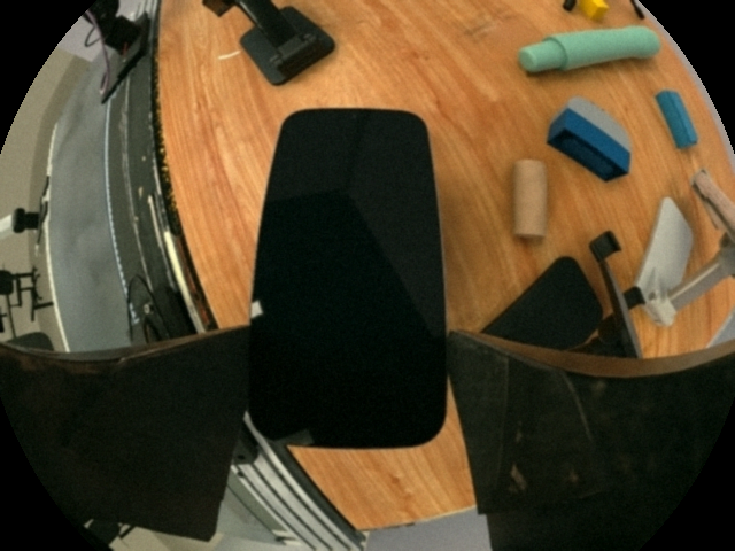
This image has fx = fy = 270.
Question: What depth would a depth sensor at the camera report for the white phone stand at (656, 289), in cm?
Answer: ~12.5 cm

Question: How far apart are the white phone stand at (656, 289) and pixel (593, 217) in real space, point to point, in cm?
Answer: ~8.7 cm

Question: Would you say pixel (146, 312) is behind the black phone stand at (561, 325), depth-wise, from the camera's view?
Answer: Yes

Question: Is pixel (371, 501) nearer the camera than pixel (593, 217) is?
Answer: No

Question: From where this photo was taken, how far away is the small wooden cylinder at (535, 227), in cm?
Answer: ~14.2 cm

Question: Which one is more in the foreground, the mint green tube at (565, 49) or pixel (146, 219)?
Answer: The mint green tube at (565, 49)

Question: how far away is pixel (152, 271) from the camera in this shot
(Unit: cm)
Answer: ~22.7 cm

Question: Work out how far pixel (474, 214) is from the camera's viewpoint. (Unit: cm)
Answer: ~17.0 cm

